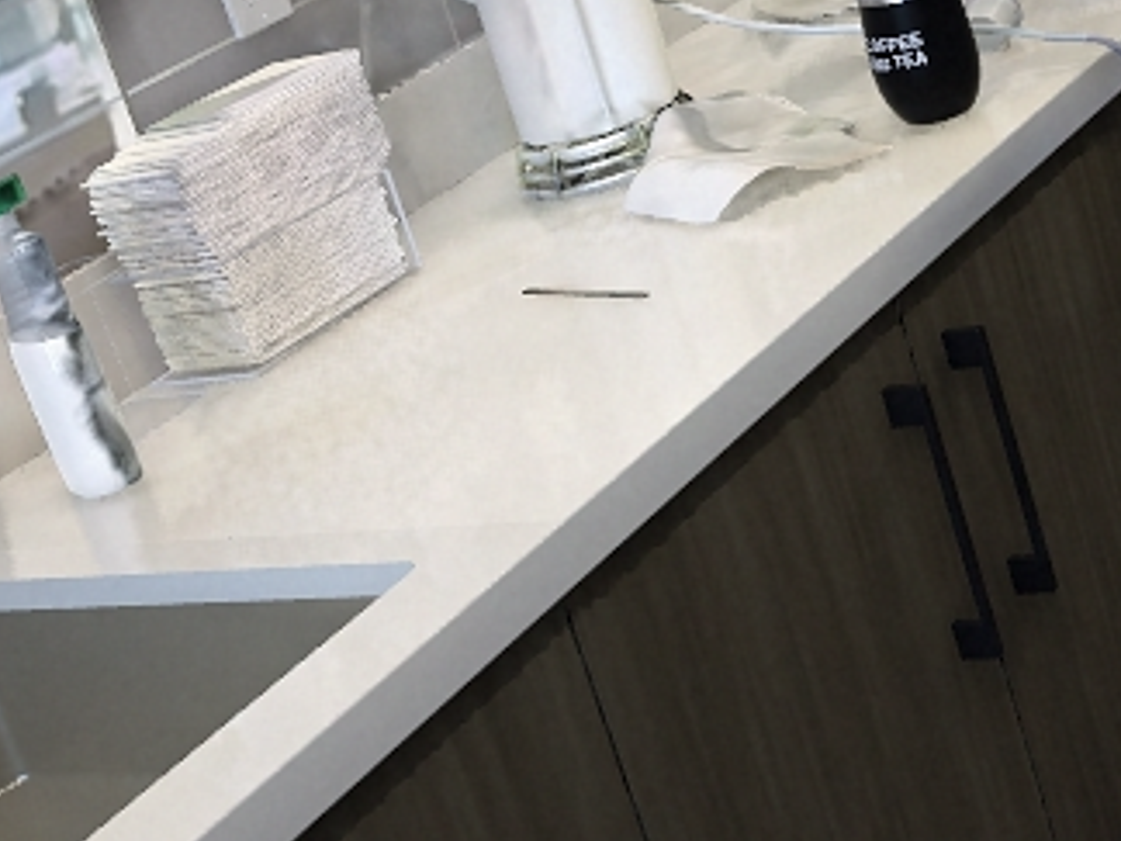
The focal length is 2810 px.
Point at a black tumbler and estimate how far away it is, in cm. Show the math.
Pixel: (942, 50)
Opposite edges: (871, 73), (971, 33)
Apparent size = √((971 - 871)² + (73 - 33)²) = 108 px
Actual size ≈ 8.6 cm
Distance = focal length × actual size / apparent size = 2810 × 8.6 / 108 = 223.8 cm
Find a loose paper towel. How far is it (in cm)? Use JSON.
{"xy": [679, 164], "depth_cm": 223.8}
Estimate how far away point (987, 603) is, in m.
2.041
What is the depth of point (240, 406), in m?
2.050
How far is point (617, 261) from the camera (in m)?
2.136
